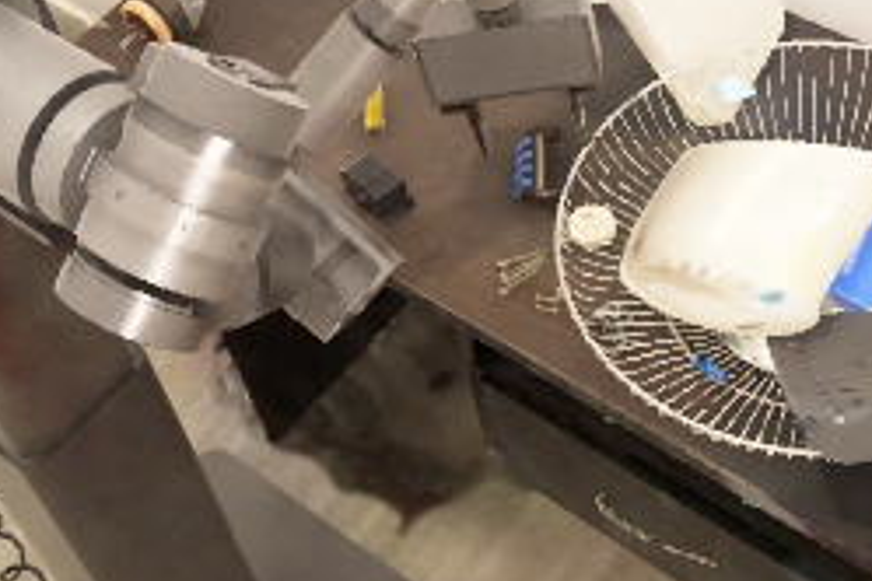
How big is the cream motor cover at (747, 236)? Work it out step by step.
Real size ~ 18.0 cm
Opposite edges: (694, 325), (805, 143)
Size in pixels = sqrt((805 - 694)**2 + (325 - 143)**2) = 213 px
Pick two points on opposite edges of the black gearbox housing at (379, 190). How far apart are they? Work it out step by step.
Real size ~ 7.0 cm
Opposite edges: (347, 164), (405, 211)
Size in pixels = sqrt((405 - 347)**2 + (211 - 164)**2) = 75 px
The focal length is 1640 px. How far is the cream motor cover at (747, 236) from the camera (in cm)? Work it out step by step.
Distance = focal length * real size / size in pixels = 1640 * 18.0 / 213 = 138.6 cm
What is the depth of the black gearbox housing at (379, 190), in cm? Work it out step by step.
Distance = focal length * real size / size in pixels = 1640 * 7.0 / 75 = 153.1 cm
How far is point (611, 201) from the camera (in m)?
1.494
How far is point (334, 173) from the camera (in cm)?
156.5
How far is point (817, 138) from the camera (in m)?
1.505
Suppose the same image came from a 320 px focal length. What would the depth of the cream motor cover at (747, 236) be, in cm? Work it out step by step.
Distance = focal length * real size / size in pixels = 320 * 18.0 / 213 = 27.0 cm
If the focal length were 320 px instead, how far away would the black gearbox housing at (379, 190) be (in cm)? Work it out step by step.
Distance = focal length * real size / size in pixels = 320 * 7.0 / 75 = 29.9 cm
